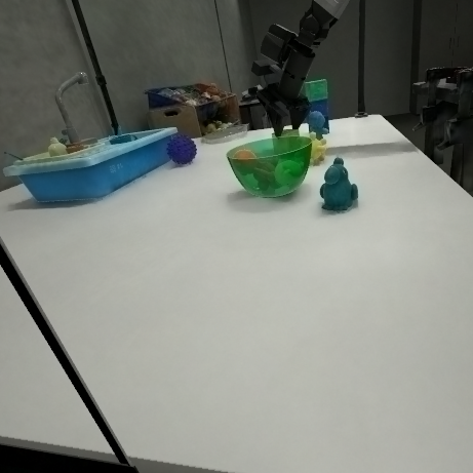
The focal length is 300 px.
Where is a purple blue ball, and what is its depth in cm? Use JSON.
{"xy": [180, 146], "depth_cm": 84.7}
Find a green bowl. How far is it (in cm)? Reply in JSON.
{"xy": [289, 171], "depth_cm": 47.9}
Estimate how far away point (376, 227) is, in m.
0.381
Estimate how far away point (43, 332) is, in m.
0.138
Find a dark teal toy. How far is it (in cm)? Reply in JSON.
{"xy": [337, 178], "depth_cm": 42.0}
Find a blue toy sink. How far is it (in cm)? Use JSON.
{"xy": [79, 160], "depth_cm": 63.9}
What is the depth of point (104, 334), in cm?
28.0
